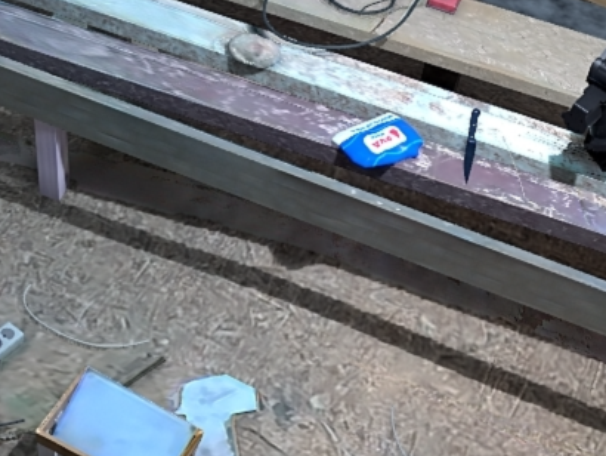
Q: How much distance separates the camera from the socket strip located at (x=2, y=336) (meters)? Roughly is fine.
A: I'd estimate 3.0 m.
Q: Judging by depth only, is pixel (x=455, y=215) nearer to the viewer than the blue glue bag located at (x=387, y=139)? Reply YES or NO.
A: NO.
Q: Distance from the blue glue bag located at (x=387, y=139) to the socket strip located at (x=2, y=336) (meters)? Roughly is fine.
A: They're about 1.1 m apart.
